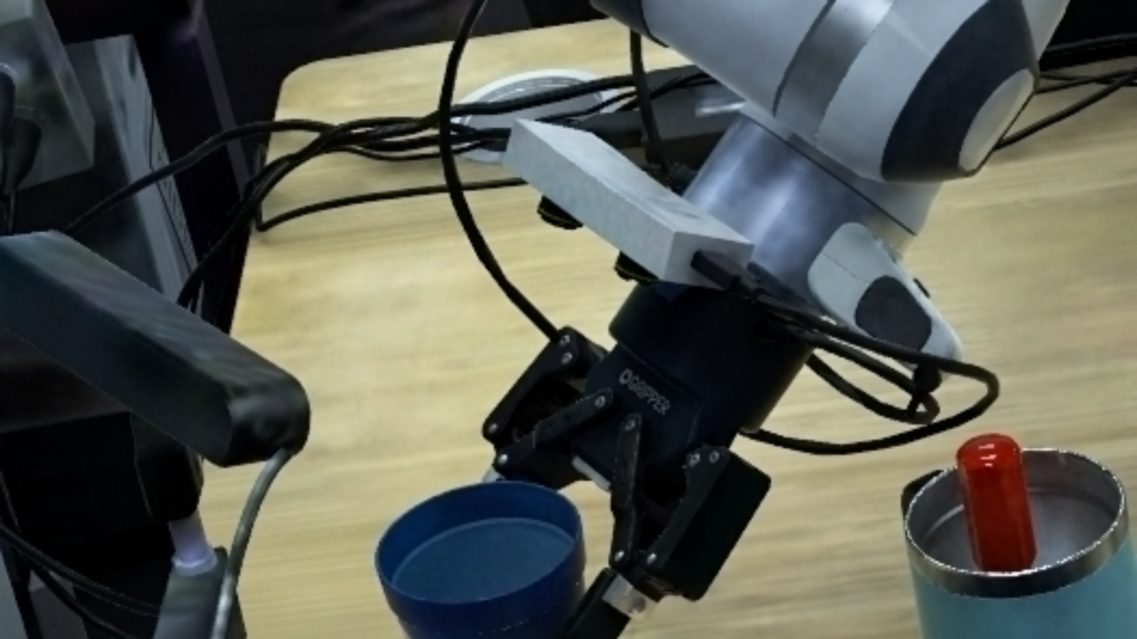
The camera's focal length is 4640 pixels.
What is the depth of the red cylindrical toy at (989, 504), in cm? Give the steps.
Actual span: about 2.5 cm
Edge pixels: (964, 509), (1028, 498)
Apparent span = sqrt((1028 - 964)^2 + (509 - 498)^2) = 65 px
Distance = focal length * actual span / apparent span = 4640 * 2.5 / 65 = 178.5 cm
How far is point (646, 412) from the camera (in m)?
1.864
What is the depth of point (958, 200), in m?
2.244
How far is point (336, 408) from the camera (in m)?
2.200
